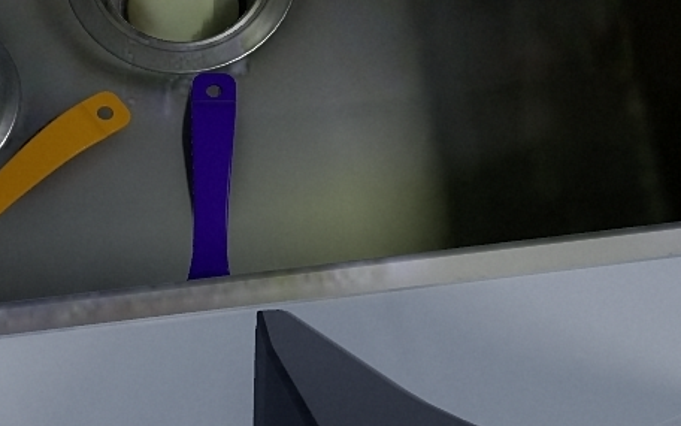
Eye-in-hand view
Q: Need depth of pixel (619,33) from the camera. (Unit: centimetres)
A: 46.7
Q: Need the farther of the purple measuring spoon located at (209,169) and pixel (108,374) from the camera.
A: purple measuring spoon located at (209,169)
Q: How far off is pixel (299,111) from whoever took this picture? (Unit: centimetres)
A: 44.0
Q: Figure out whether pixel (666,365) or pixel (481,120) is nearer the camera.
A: pixel (666,365)
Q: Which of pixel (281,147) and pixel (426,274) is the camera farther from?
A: pixel (281,147)
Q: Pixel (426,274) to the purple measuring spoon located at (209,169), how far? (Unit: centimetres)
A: 22.5
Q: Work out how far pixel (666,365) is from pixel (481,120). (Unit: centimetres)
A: 25.4
